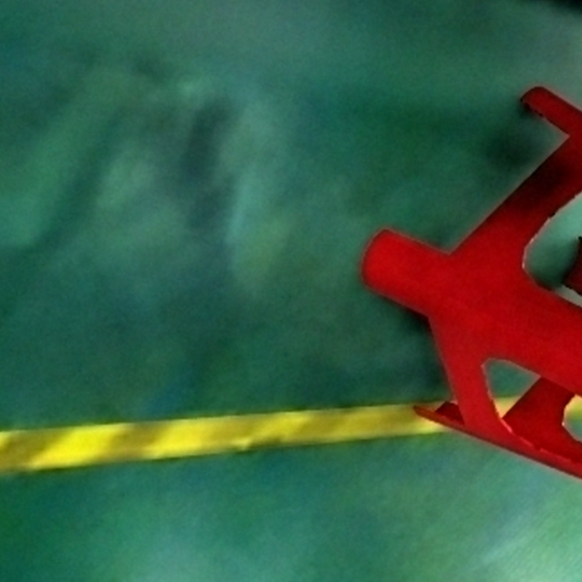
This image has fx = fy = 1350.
- Which is nearer to us in this shot, the spot at (154, 120) or the spot at (530, 266)?
- the spot at (154, 120)
- For this image, determine the depth of the spot at (22, 26). Answer in feet.
- 4 ft
- distance from camera to the spot at (534, 154)? Answer in feet.
- 6 ft
- What distance is there between the spot at (22, 26) and the spot at (376, 564)? Answer in feet.
- 4 ft
